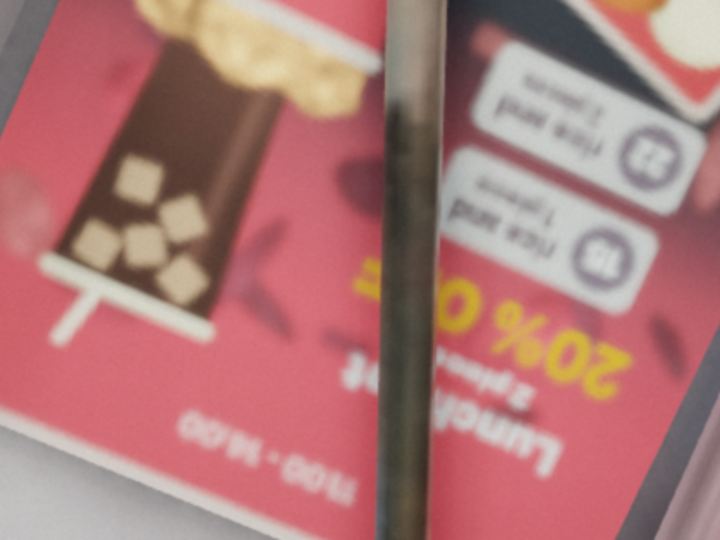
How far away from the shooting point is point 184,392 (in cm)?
16.8

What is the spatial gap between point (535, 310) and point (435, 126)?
3.2cm

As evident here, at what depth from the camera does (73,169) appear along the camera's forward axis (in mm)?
161

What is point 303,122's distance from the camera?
0.525 feet

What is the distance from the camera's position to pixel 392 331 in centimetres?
16.0

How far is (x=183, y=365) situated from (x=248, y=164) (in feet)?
0.10

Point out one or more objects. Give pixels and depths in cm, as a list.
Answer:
- dark pencil (411, 241): 15.7 cm

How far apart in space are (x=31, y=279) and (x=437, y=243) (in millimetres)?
58

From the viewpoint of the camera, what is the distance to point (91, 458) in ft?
0.56

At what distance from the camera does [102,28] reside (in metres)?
0.16

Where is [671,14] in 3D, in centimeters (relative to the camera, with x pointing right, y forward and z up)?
(4.4, 15.8, 3.6)

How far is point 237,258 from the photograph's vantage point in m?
0.16

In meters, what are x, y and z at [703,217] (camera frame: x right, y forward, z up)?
(0.051, 0.165, 0.008)

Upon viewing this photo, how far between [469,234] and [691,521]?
0.202 ft

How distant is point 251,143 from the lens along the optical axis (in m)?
0.16
